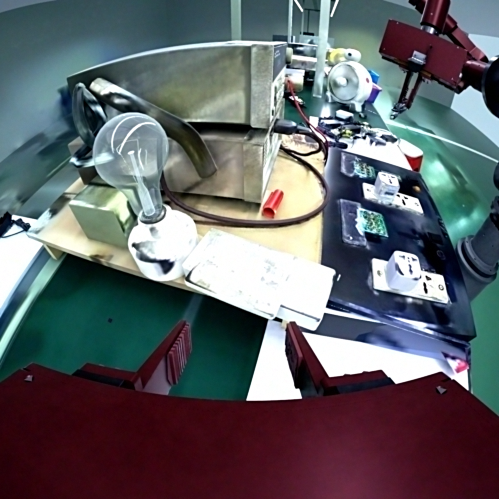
Q: What planar move lines the claw up with the white rectangular box near <293, 281>, no forward motion in centimeters?
A: About 5.1 centimeters to the right and 1.7 centimeters up.
Q: Shift the hand to face the point at <31, 360>: how much over and up or down in centimeters?
A: 34.3 centimeters to the left and 13.1 centimeters down, then it's aligned.
Q: Under 19 centimeters from my fingertips to the point at <73, 331>? True or false?
A: false
Q: what depth is the point at <383, 217> at
Give it in centimeters.
A: Looks like 36.5 centimeters.
Q: Sideways distance, fingertips to the point at <383, 217> in centimeters?
A: It comes to 22.8 centimeters to the right.
